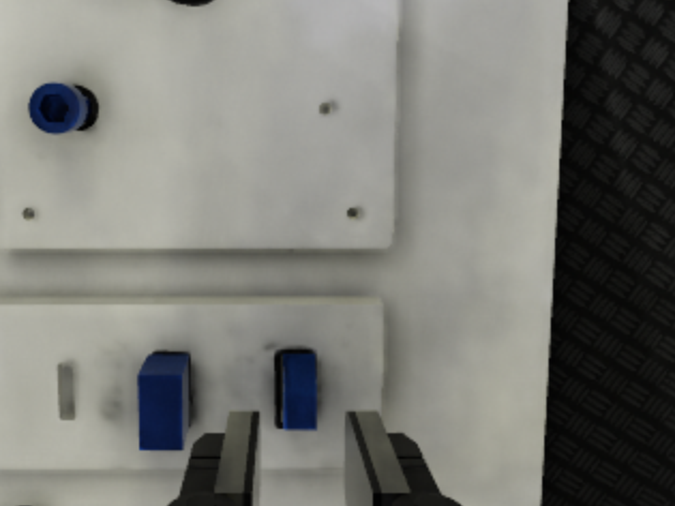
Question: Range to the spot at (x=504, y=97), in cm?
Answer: 20.8 centimetres

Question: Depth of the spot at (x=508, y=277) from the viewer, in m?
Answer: 0.219 metres

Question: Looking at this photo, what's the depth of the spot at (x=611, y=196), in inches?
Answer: 8.8 inches

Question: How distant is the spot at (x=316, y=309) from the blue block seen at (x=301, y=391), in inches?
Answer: 0.9 inches

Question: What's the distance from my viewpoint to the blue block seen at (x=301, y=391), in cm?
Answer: 19.6 centimetres

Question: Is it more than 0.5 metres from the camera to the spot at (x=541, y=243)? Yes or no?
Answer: no

